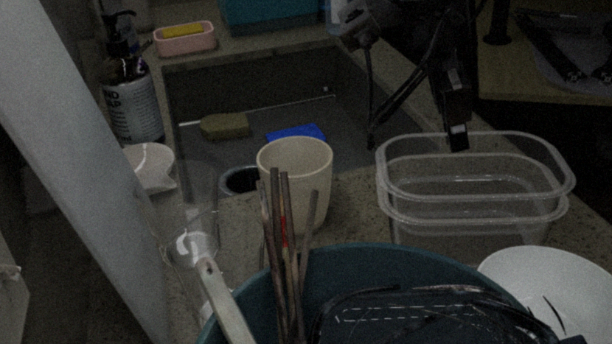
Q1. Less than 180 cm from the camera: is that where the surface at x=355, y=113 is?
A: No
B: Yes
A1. B

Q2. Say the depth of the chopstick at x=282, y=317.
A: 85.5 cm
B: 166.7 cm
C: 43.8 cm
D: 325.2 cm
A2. C

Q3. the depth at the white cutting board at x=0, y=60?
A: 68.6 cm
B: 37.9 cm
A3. B

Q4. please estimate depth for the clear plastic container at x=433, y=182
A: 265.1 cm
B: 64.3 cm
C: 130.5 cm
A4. B

